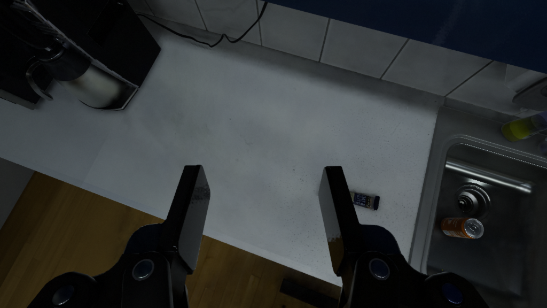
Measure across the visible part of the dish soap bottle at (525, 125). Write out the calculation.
Actual size ≈ 5.6 cm
Edge pixels: (523, 117), (529, 137)
Size in pixels = √((529 - 523)² + (137 - 117)²) = 21 px
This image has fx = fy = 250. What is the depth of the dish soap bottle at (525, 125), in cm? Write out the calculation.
Distance = focal length × actual size / size in pixels = 250 × 5.6 / 21 = 66.7 cm
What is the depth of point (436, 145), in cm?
72.4
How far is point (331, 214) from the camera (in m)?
0.092
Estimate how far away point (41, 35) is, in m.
0.552
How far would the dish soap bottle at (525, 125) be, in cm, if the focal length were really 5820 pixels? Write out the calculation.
Distance = focal length × actual size / size in pixels = 5820 × 5.6 / 21 = 1552.0 cm
